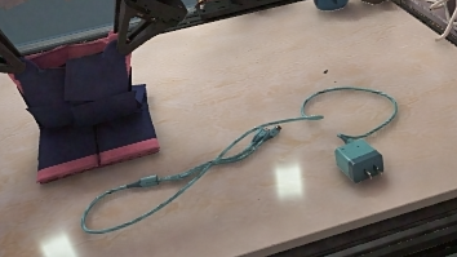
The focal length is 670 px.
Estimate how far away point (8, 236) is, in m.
0.76
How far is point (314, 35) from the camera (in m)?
1.16
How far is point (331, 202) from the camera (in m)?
0.74
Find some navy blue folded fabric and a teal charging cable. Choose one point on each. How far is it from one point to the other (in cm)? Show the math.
Navy blue folded fabric: pixel (72, 87), depth: about 85.9 cm
Teal charging cable: pixel (146, 182), depth: about 80.9 cm
Gap across the image: about 15.9 cm
Depth gap = 85.9 - 80.9 = 5.0 cm
Distance = sqrt(gap across the image^2 + depth gap^2) = sqrt(15.9^2 + 5.0^2) = 16.7 cm
